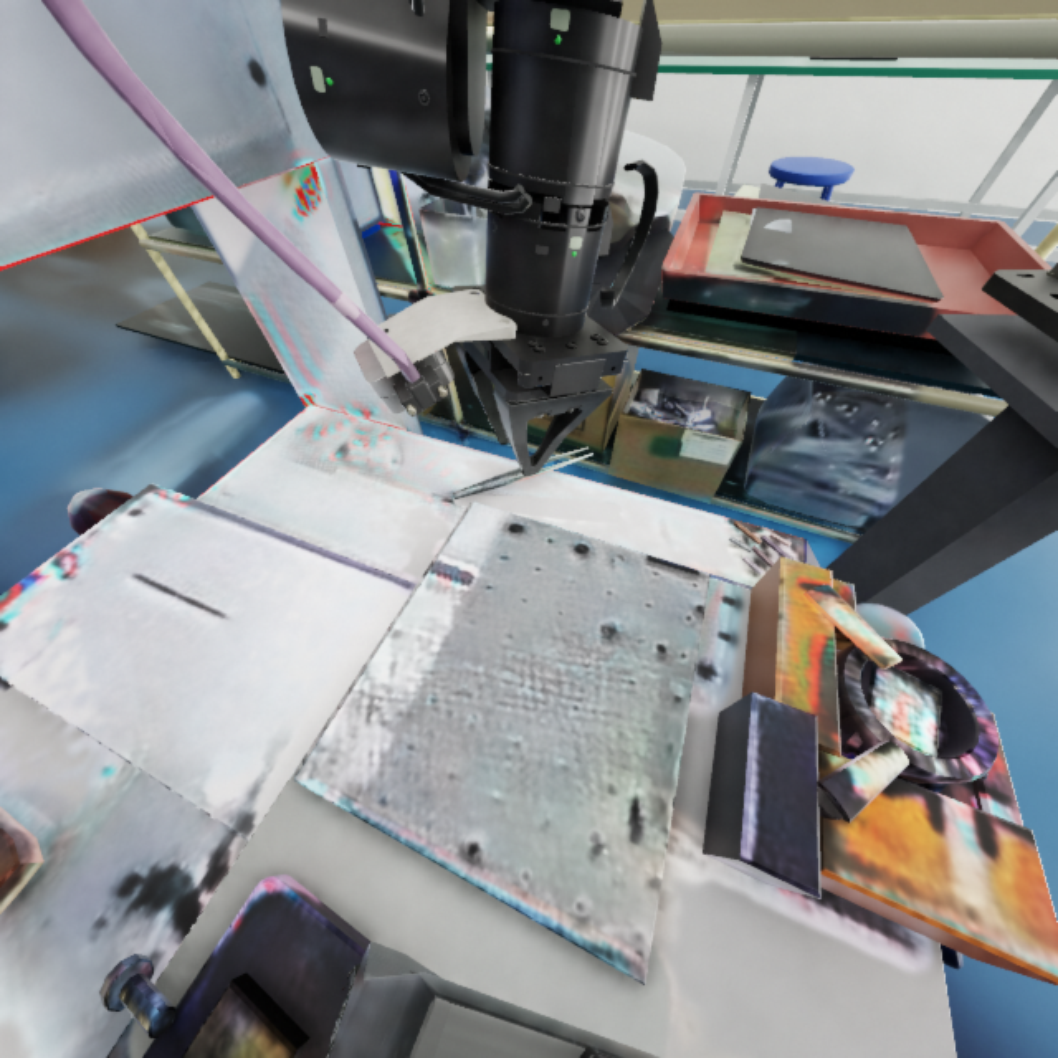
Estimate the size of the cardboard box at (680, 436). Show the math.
Real size ≈ 28.1 cm
Edges: (618, 423), (738, 449)
Apparent size = √((738 − 618)² + (449 − 423)²) = 123 px
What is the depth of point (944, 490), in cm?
30.7
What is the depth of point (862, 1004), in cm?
11.9
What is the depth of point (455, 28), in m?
0.138
